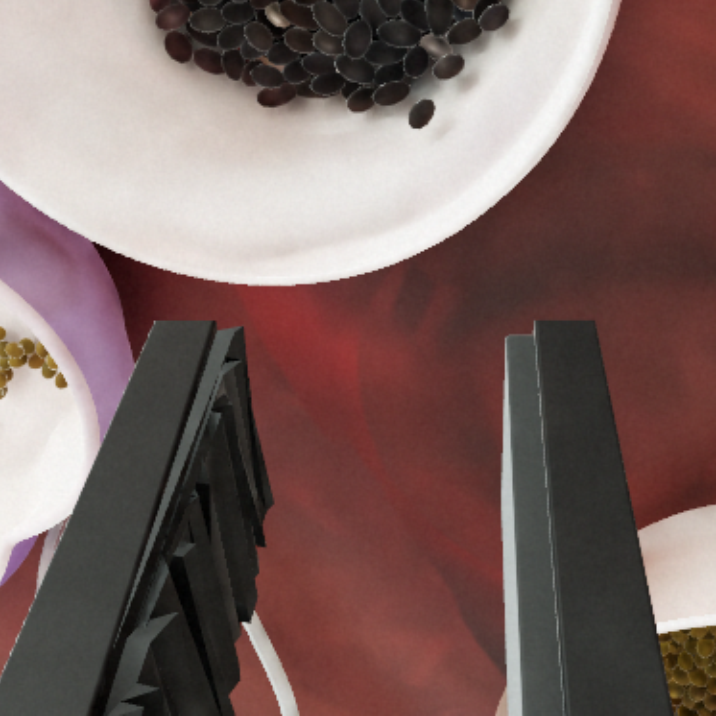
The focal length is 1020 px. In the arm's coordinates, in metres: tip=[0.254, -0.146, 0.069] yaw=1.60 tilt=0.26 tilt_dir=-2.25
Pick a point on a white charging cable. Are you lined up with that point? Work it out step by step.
White charging cable: at (288, 703)
Where the gripper would land: (474, 218)
Offset right in the image ≈ -0.053 m
Offset up in the image ≈ -0.152 m
Image right, in the arm's axes = (cos(yaw), sin(yaw)) = (cos(1.60), sin(1.60)) = (-0.029, 1.000)
Image up, in the arm's axes = (-sin(yaw), cos(yaw)) = (-1.000, -0.029)
Move = offset right × image right + offset up × image up = -0.053 × (-0.029, 1.000) + (-0.152) × (-1.000, -0.029) = (0.154, -0.049) m
Goal = tip + move = (0.254, -0.146) + (0.154, -0.049) = (0.408, -0.195) m
Distance to move = √(0.154² + (-0.049)²) = 0.162 m
Lined up (within 0.02 m)? 0.162 ≥ 0.02, so no
